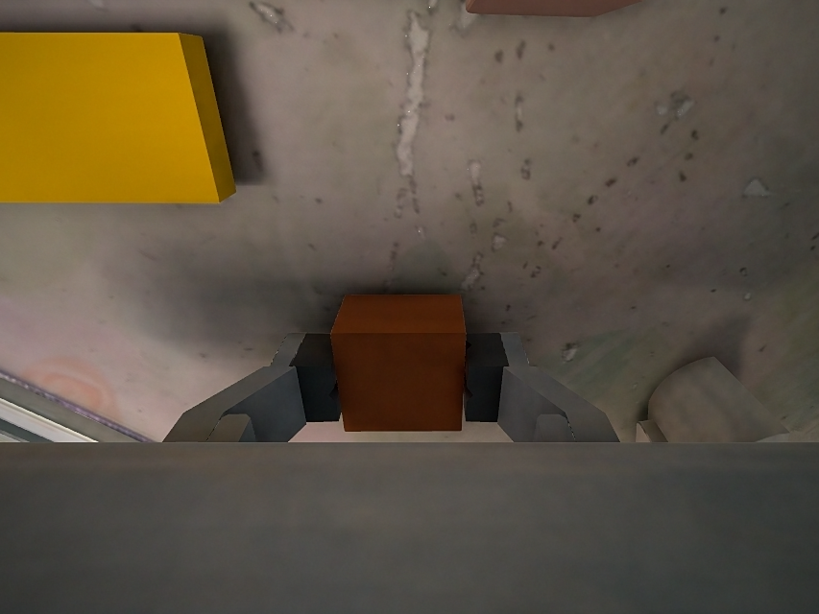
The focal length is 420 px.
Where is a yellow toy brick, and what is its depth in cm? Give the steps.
Position in the image: (99, 107)
Opposite edges: (86, 202), (87, 32)
Size in the image = sqrt((87 - 86)**2 + (202 - 32)**2) = 170 px
Actual size ~ 3.3 cm
Distance = focal length * actual size / size in the image = 420 * 3.3 / 170 = 8.2 cm
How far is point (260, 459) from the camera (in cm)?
6.3
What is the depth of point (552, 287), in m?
0.12
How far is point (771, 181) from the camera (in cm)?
10.4
